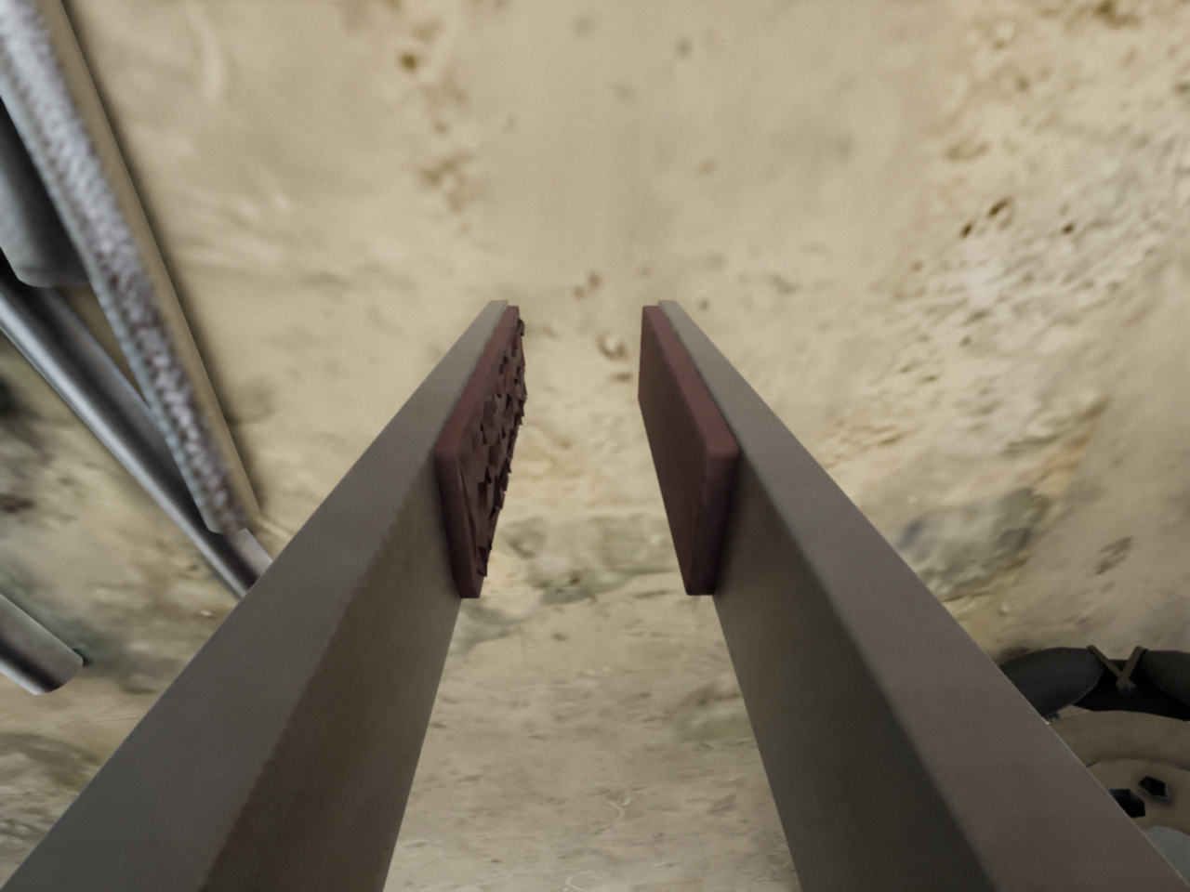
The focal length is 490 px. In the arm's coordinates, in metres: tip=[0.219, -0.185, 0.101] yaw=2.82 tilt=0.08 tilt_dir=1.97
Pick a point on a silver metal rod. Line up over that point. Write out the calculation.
Silver metal rod: at (78, 188)
Going straight down, the gripper lands at: (577, 311)
Offset right in the picture ~ -0.089 m
Offset up in the picture ~ 0.028 m
Picture right, in the arm's axes = (cos(yaw), sin(yaw)) = (cos(2.82), sin(2.82)) = (-0.949, 0.316)
Picture up, in the arm's axes = (-sin(yaw), cos(yaw)) = (-0.316, -0.949)
Move = offset right * picture right + offset up * picture up = -0.089 * (-0.949, 0.316) + 0.028 * (-0.316, -0.949) = (0.076, -0.055) m
New position = tip + move = (0.219, -0.185) + (0.076, -0.055) = (0.295, -0.240) m
Length of the move = sqrt(0.076**2 + (-0.055)**2) = 0.094 m
Lined up already (within 0.02 m)? 0.094 >= 0.02, so no
